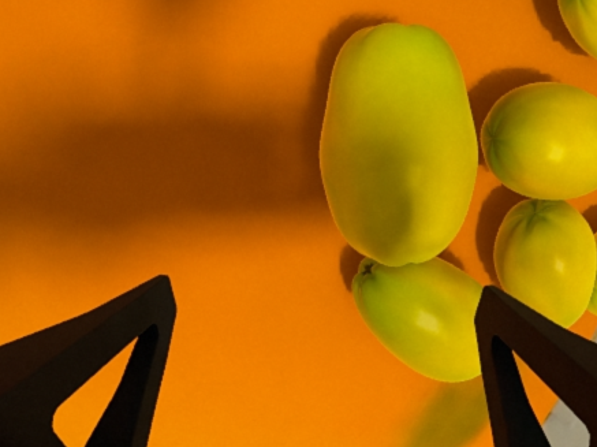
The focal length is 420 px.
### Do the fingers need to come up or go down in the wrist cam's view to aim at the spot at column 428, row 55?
up

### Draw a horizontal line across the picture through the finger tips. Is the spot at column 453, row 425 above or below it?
below

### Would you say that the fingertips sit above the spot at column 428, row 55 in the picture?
no

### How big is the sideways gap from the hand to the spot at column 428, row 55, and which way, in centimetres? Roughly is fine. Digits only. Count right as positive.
+4

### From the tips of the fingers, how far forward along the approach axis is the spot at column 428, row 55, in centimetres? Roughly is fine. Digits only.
7

